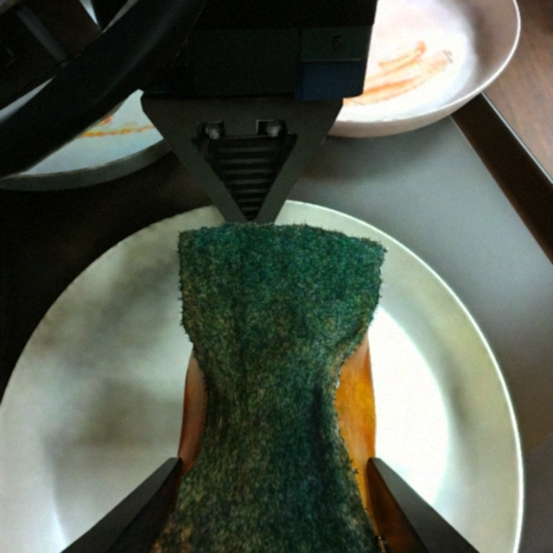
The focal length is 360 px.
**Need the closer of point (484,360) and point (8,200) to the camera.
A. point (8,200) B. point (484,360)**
B

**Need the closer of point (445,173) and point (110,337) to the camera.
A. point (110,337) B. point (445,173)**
A

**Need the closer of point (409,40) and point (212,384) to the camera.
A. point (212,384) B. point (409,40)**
A

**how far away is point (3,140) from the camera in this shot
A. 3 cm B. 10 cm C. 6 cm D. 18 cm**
A

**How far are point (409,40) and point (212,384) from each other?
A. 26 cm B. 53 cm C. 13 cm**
A

